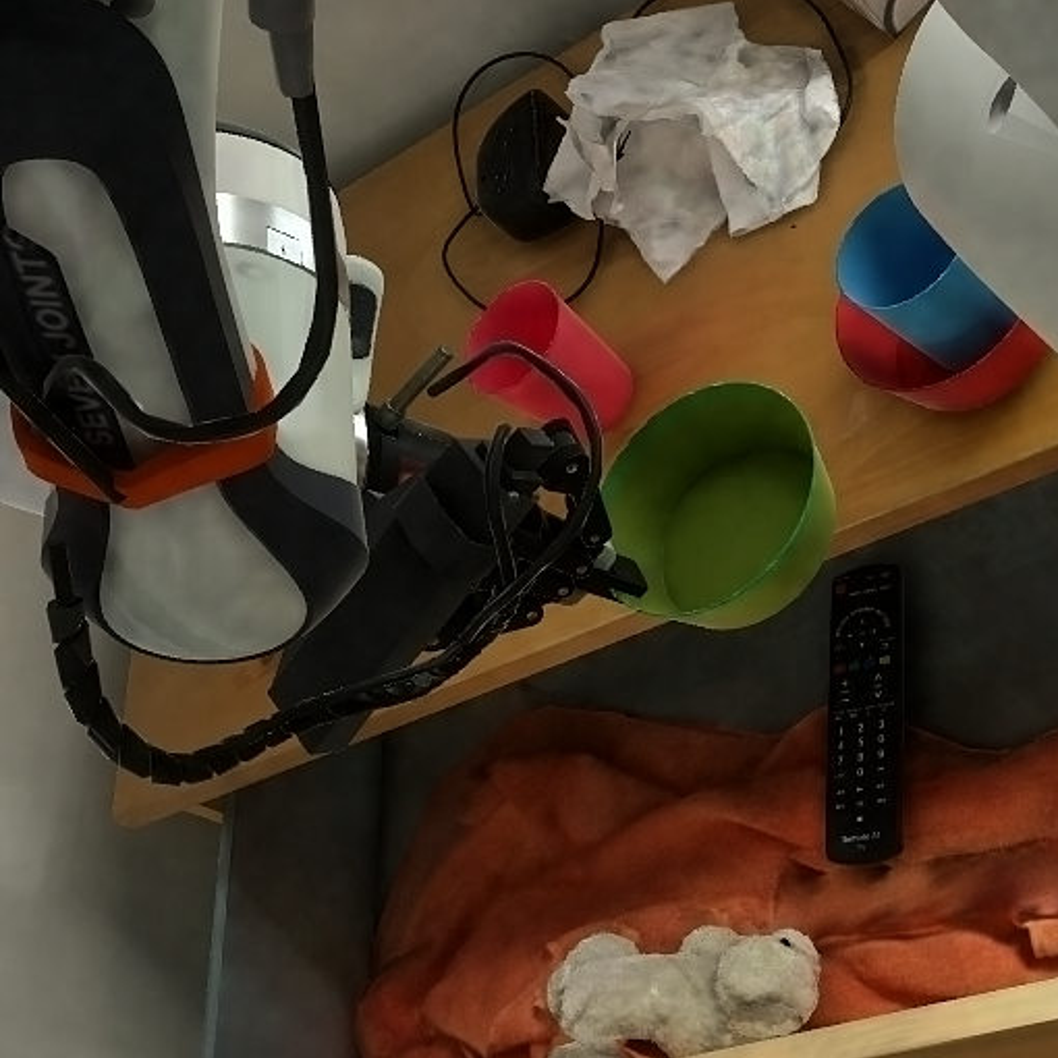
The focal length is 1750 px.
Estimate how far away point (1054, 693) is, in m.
1.093
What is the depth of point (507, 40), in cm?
131.8
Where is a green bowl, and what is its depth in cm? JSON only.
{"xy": [714, 480], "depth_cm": 86.9}
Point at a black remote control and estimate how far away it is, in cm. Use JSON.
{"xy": [857, 669], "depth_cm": 115.5}
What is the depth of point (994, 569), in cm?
115.3
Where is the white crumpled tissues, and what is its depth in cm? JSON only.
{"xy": [716, 127], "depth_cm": 105.7}
